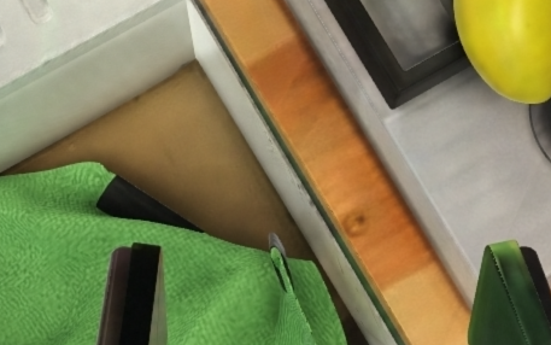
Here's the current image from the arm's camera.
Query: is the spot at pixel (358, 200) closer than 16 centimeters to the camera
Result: No.
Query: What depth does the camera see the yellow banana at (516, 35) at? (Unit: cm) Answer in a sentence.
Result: The estimated depth of the yellow banana at (516, 35) from the camera is 25.5 centimeters.
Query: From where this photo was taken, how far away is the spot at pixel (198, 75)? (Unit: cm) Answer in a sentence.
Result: In this image, the depth of the spot at pixel (198, 75) is roughly 40.8 centimeters.
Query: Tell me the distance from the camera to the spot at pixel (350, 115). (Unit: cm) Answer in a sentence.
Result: Looking through the camera, the spot at pixel (350, 115) is about 31.3 centimeters away.
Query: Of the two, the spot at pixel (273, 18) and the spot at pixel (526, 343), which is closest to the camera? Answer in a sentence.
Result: Between the spot at pixel (526, 343) and the spot at pixel (273, 18), the nearer to the camera turns out to be the spot at pixel (526, 343).
